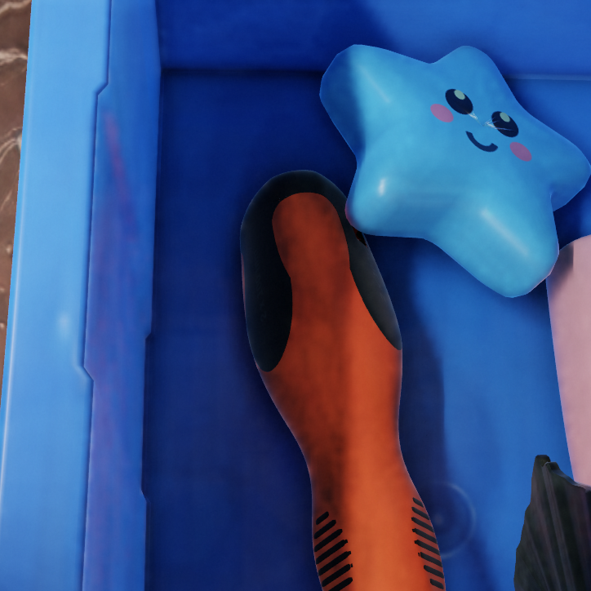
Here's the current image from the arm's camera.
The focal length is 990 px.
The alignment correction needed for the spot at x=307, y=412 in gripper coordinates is 0.025 meters right and 0.024 meters down.
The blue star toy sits 0.206 meters from the camera.
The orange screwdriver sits 0.190 meters from the camera.
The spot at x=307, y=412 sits 0.190 meters from the camera.
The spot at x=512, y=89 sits 0.248 meters from the camera.
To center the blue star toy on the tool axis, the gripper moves 0.043 meters right and 0.031 meters up.
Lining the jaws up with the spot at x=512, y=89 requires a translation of 0.082 meters right and 0.030 meters up.
